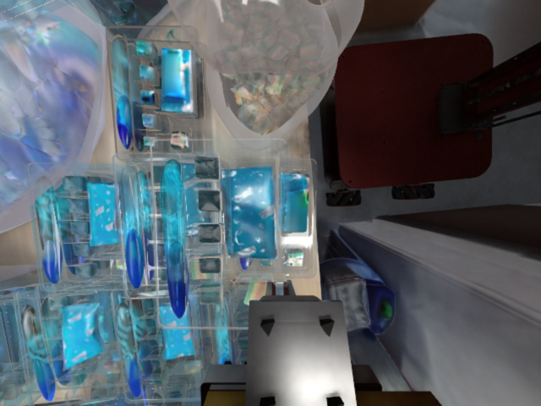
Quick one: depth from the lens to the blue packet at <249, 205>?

Estimated at 0.129 meters.

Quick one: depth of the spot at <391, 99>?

Estimated at 0.609 meters.

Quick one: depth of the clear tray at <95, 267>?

Estimated at 0.194 meters.

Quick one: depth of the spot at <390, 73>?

Estimated at 0.602 meters.

